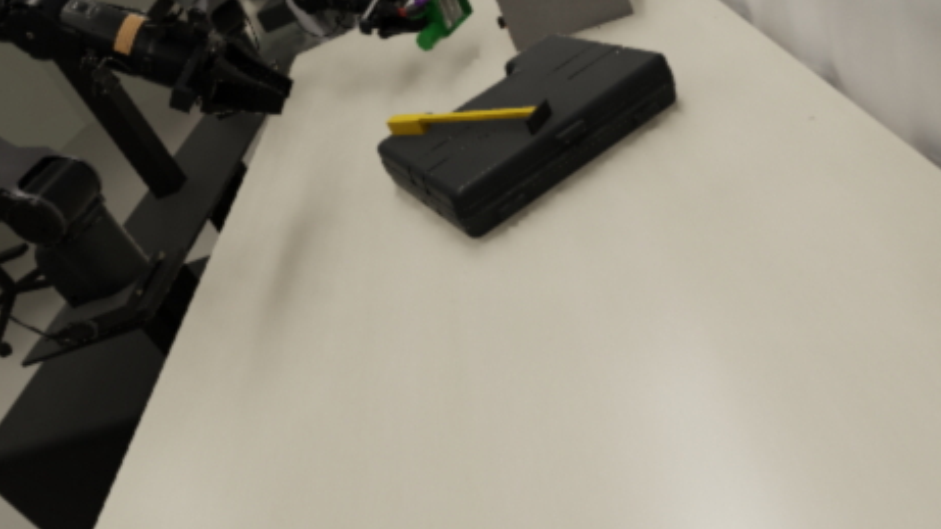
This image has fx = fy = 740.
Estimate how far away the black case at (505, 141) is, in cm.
74.8
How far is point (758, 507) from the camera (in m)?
0.390
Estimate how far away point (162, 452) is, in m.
0.643
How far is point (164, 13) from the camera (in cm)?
67.8
